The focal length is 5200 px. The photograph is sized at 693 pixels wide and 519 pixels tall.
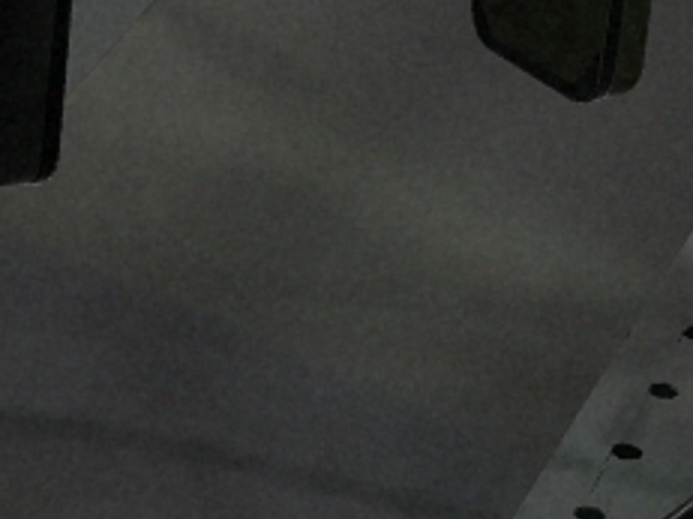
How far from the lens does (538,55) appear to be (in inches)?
20.48

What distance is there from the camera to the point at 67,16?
0.47 meters

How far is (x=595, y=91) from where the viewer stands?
1.684 ft

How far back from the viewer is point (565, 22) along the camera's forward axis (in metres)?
0.52

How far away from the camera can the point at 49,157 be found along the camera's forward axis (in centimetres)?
47.8

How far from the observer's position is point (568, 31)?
515 mm

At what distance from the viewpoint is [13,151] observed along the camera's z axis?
18.74 inches

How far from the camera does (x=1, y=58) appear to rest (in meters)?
0.47

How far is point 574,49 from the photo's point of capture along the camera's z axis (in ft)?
1.69

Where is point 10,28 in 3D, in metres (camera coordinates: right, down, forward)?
(-0.030, -0.021, 0.471)

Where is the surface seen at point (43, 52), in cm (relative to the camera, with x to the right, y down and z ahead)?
(-2.8, -1.9, 47.4)
